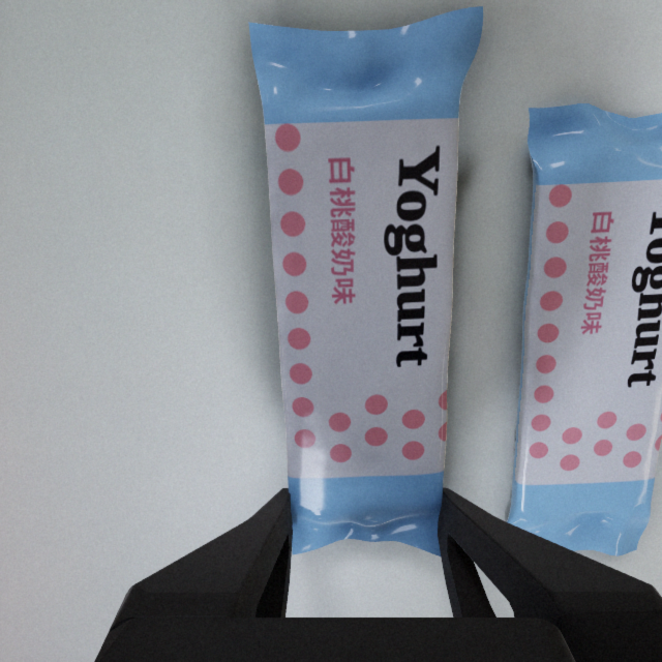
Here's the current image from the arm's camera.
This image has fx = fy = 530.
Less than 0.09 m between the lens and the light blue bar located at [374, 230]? Nope.
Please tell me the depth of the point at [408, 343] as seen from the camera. Around 0.136 m.
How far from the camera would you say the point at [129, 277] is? Around 0.156 m.
